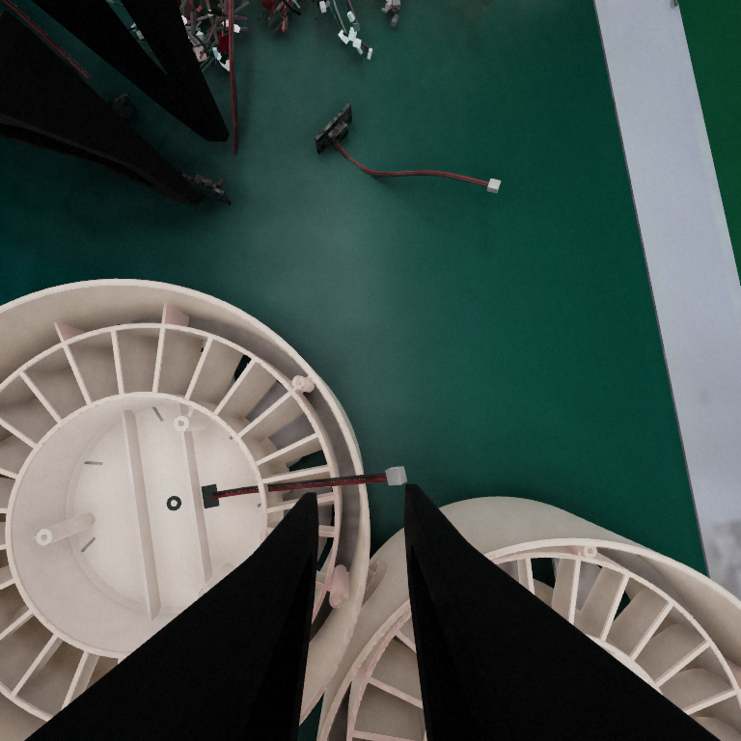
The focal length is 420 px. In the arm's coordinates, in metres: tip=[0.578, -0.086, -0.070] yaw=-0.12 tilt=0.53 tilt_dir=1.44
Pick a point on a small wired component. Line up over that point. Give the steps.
Small wired component: pixel (232, 41)
Spot straight below the gripper: (361, 502)
Gap right in the picture ≈ -0.051 m
Gap up in the picture ≈ 0.174 m
Picture right, in the arm's axes = (cos(yaw), sin(yaw)) = (cos(-0.12), sin(-0.12)) = (0.993, -0.120)
Picture up, in the arm's axes = (-sin(yaw), cos(yaw)) = (0.120, 0.993)
Move = gap right × picture right + gap up × picture up = -0.051 × (0.993, -0.120) + 0.174 × (0.120, 0.993) = (-0.030, 0.179) m
Goal = tip + move = (0.578, -0.086) + (-0.030, 0.179) = (0.548, 0.093) m
Distance to move = √((-0.030)² + 0.179²) = 0.181 m
Lined up already (within 0.02 m)? 0.181 ≥ 0.02, so no
